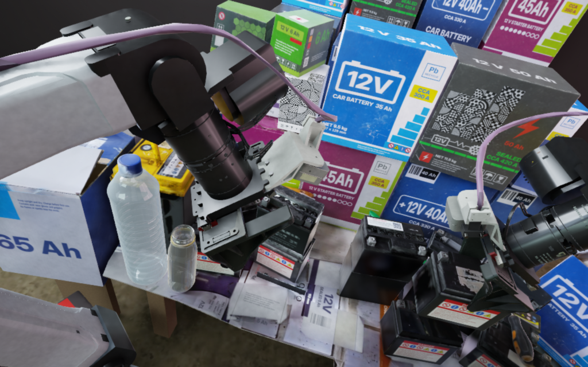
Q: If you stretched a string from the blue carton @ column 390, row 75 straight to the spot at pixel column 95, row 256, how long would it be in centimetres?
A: 64.6cm.
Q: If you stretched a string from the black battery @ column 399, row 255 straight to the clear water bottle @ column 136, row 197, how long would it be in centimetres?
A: 44.2cm.
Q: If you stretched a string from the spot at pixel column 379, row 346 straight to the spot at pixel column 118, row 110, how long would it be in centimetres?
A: 60.9cm.
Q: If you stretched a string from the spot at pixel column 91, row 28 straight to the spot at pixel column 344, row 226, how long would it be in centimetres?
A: 70.7cm.
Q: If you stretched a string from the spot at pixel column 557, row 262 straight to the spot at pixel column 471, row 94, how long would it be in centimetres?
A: 128.4cm.
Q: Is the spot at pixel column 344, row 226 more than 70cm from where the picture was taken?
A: Yes.
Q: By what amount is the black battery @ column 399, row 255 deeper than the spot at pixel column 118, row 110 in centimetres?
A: 34.7cm.
